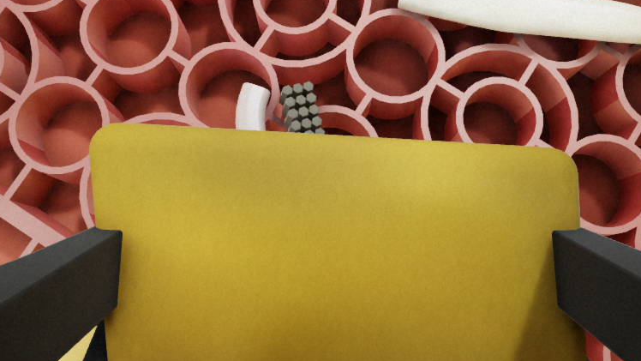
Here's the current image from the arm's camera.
(1) closer to camera: point <32, 118> or point <181, 341>?
Solution: Point <181, 341>.
(2) depth from camera for point <514, 165>
Use m.
Solution: Approximately 0.086 meters.
(3) How much distance separates the camera from point <161, 350>? Use m.
Solution: Approximately 0.084 meters.
(4) Distance of point <308, 260> from the lens? Use m.
Solution: Approximately 0.085 meters.
(5) From the camera, how far is point <113, 297>? Use m.
Solution: Approximately 0.083 meters.
(6) Guess how far point <315, 348> is from the lens. Use m.
Solution: Approximately 0.084 meters.
